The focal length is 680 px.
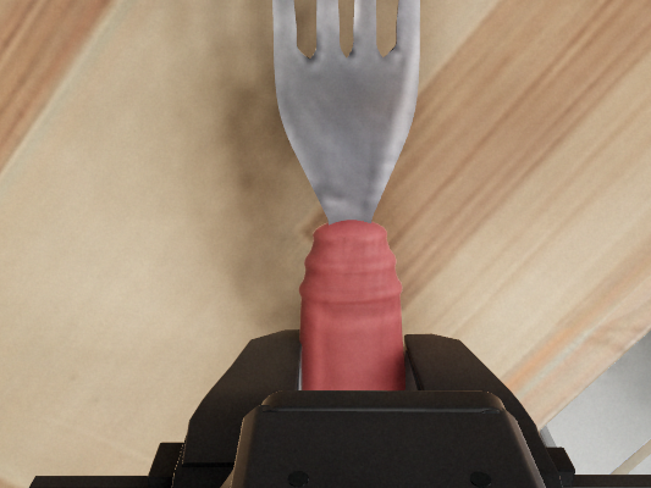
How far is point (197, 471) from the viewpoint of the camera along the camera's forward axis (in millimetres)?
92

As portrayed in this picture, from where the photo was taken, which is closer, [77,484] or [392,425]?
[392,425]

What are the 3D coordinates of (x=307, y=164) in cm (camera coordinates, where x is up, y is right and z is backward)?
(1.5, -0.3, -12.4)

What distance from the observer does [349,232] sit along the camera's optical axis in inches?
4.84

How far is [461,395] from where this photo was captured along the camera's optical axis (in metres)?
0.070

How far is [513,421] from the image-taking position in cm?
6.8

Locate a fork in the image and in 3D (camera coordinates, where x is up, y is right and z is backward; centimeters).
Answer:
[351, 96], at (2.7, 0.5, -12.3)

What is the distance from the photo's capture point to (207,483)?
9.1 centimetres

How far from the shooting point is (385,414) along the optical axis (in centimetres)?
6.8

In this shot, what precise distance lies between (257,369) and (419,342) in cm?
3.3

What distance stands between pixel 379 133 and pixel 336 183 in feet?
0.039

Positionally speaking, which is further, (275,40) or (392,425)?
(275,40)

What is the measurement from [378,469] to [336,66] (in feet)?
0.263

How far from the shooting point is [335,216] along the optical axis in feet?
0.410

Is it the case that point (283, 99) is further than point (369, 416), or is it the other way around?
point (283, 99)

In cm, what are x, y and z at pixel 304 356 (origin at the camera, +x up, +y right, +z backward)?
(-2.1, -0.4, -12.9)

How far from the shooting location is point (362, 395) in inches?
2.75
